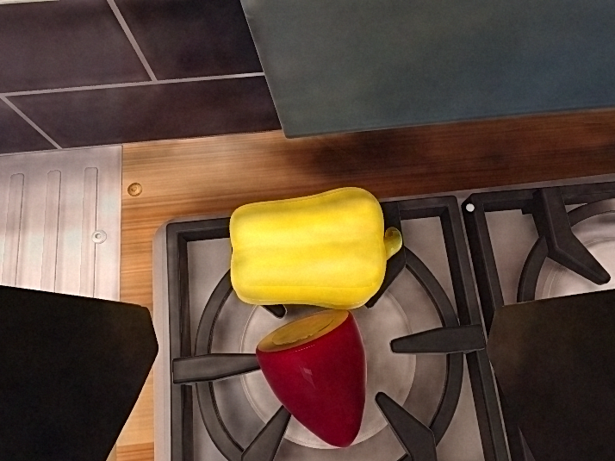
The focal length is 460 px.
Question: Please report the distance between the lens and the point at 403,390.
Answer: 7.6 inches

Question: Please report the distance between the lens and the dark red tapered toy.
Answer: 6.1 inches

Question: Please report the distance between the lens and the point at 605,227.
Answer: 8.7 inches

Question: Please report the distance between the lens and the yellow pepper.
Answer: 6.1 inches

Question: Please report the distance between the lens and the point at 76,200.
Answer: 9.1 inches

Question: How much left-right adjustment before the fingers are lined up with the yellow pepper?
Answer: 0.3 inches right

Question: Lining up with the point at 403,390 — what's the left/right and up/down move for the gripper?
Answer: 1.3 inches right, then 3.6 inches down

